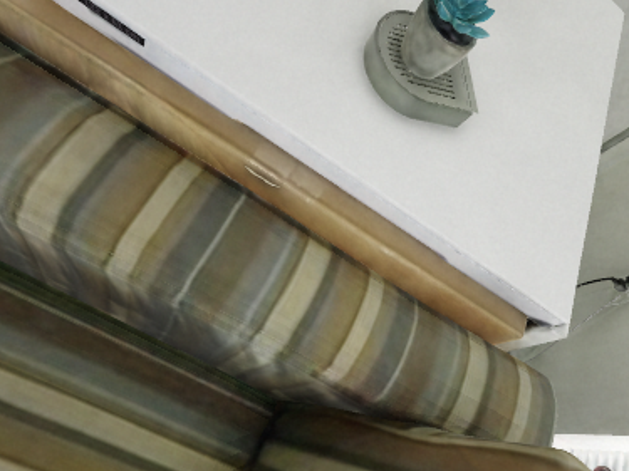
### What's the camera depth reading for the blue succulent at (455, 15)? Use mm.
Approximately 421 millimeters.

### If I drew a straight line from pixel (455, 56) to the blue succulent at (455, 15), how long would it be? Use mm.
Approximately 32 millimeters.

### Looking at this photo, what's the depth of pixel (472, 352)? Use mm.
Approximately 459 millimeters.

### Depth reading at pixel (114, 160)? Use mm.
Approximately 404 millimeters.

### Which is at a greater distance from the camera, pixel (455, 56) or pixel (143, 389)?
Pixel (143, 389).

